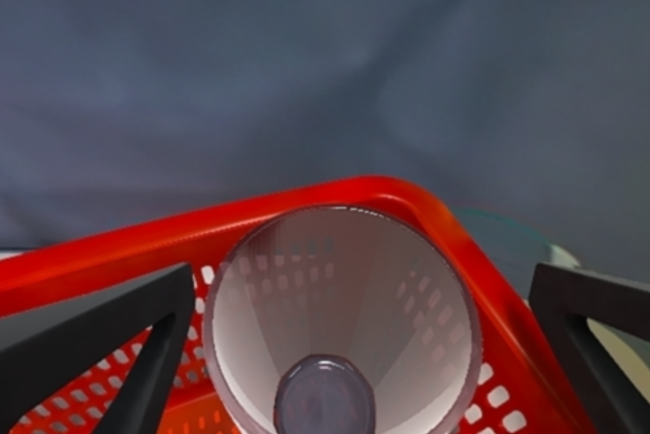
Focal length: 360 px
* **L/R of the glass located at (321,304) w.r.t. gripper:** left
* **pixel (483,355) distance (gripper tips):** 5.4 centimeters
* **lateral correction for pixel (115,257):** left 8.7 centimeters
* **the glass ahead of fingertips along the gripper's axis:** 4.9 centimeters
* **fingertips to pixel (115,257) along approach axis:** 2.6 centimeters
